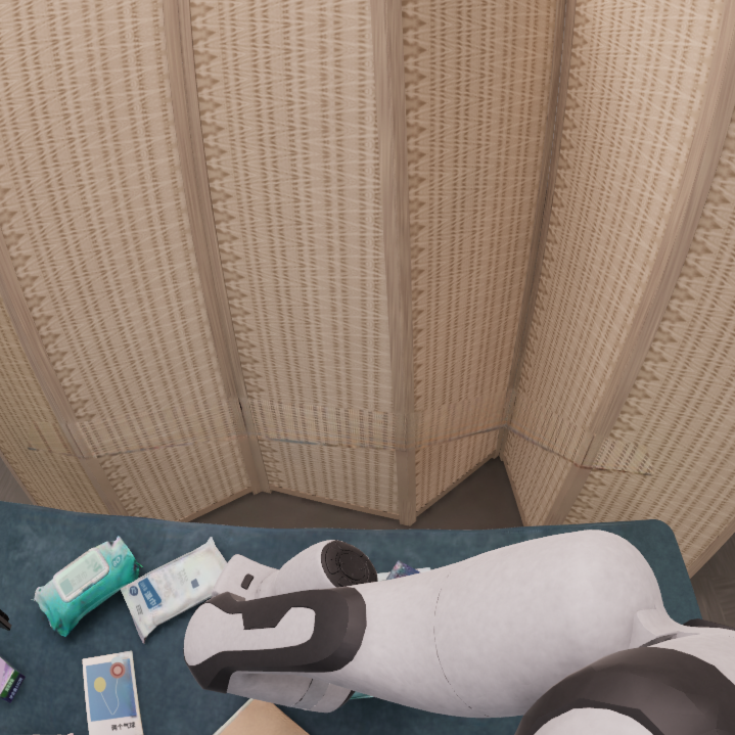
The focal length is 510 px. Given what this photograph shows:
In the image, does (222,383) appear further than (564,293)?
Yes

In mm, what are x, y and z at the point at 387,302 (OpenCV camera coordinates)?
(45, -148, 1139)

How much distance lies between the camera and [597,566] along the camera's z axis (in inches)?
8.57

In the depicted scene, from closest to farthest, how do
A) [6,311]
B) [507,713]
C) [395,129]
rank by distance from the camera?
[507,713] → [395,129] → [6,311]

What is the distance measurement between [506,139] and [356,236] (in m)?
0.43

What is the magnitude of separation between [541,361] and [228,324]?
35.82 inches

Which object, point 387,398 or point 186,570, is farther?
point 387,398

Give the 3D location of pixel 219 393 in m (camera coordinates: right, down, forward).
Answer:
(-0.442, 0.072, 1.472)

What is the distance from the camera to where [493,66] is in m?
0.94

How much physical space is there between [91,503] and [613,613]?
1676 mm

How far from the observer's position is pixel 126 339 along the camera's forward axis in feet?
3.93

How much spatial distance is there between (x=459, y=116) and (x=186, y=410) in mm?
1076

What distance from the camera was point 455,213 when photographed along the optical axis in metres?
1.10

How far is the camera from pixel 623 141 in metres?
0.92

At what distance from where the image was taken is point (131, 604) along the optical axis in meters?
0.71

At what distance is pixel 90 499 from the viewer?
1.46 metres

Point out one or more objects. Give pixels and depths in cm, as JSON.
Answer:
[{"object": "green wet wipes pack", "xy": [109, 572], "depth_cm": 72.2}]

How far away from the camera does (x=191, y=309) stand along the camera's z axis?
127.0 cm
